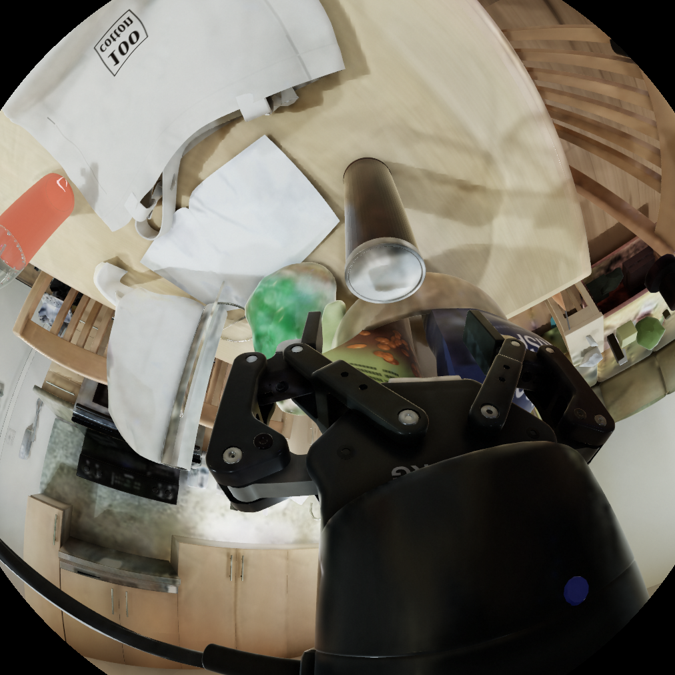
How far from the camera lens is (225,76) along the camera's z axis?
0.145m

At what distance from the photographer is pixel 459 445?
0.072m

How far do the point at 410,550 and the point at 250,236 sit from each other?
378mm

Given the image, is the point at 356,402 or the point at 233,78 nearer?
the point at 356,402

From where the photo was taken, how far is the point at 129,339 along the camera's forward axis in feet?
1.051

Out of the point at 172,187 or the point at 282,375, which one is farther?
the point at 172,187

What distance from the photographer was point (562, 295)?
1.429 m

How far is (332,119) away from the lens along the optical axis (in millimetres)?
226

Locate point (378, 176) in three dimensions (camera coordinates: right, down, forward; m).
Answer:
(0.038, -0.150, 0.229)

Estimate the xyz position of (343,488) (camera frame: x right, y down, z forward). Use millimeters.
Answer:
(2, 37, 63)

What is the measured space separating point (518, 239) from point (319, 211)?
288mm

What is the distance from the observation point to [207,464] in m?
0.066

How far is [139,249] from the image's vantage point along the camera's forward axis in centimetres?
34.9

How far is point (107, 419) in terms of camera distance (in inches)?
39.57

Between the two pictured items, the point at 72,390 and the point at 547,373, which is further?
the point at 72,390

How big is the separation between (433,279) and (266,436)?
11.39 inches

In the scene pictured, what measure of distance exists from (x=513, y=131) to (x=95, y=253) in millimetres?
634
